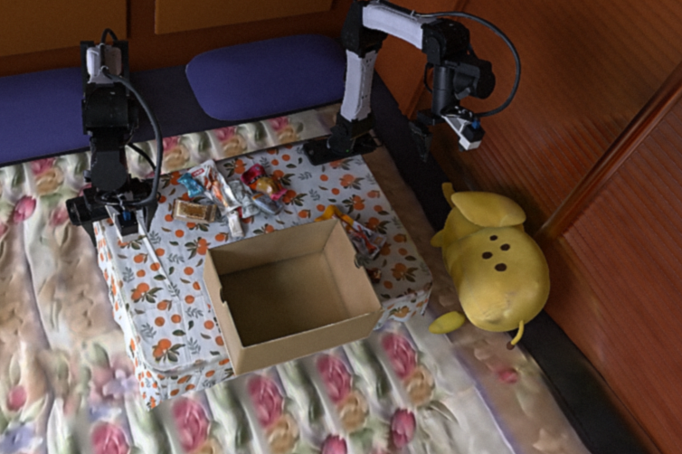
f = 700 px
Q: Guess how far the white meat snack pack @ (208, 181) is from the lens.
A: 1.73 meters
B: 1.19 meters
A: A
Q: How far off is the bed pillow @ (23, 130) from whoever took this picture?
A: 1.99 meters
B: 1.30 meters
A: A
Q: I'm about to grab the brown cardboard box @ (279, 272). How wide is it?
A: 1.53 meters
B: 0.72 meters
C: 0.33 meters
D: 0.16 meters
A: C
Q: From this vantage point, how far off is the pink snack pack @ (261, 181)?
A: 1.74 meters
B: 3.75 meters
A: A
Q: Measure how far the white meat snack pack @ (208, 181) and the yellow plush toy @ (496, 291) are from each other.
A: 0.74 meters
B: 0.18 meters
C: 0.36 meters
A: A
